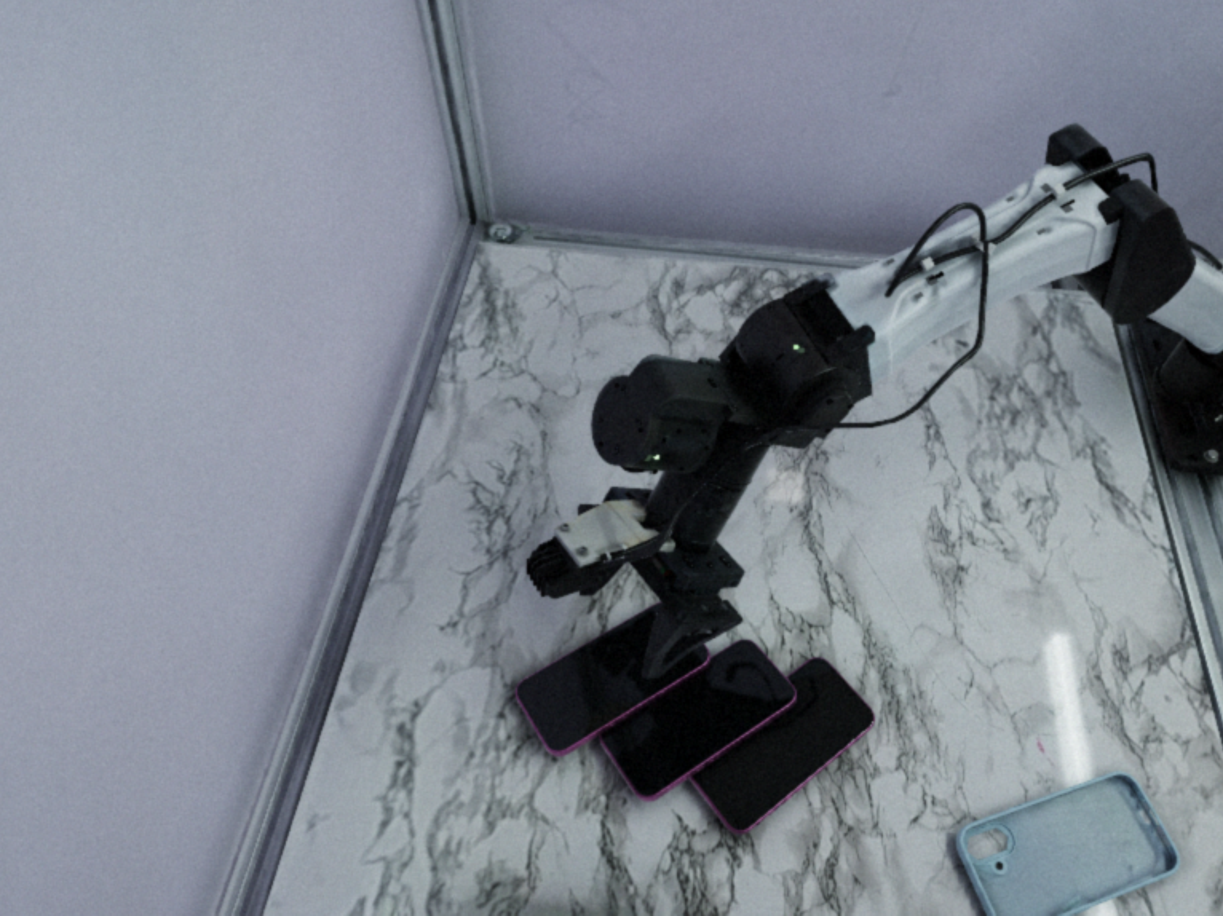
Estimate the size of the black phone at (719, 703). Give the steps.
Physical size ≈ 14.7 cm
Endpoints: (619, 772), (775, 666)
Size in pixels = √((775 − 619)² + (772 − 666)²) = 189 px
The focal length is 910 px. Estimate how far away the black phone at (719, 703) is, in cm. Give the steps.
Distance from the camera = focal length × physical size ÷ size in pixels = 910 × 14.7 ÷ 189 = 70.8 cm
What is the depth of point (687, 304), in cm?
97.7
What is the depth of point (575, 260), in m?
1.010
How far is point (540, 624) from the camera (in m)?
0.753
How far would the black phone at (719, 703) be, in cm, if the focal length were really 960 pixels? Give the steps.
Distance from the camera = focal length × physical size ÷ size in pixels = 960 × 14.7 ÷ 189 = 74.7 cm
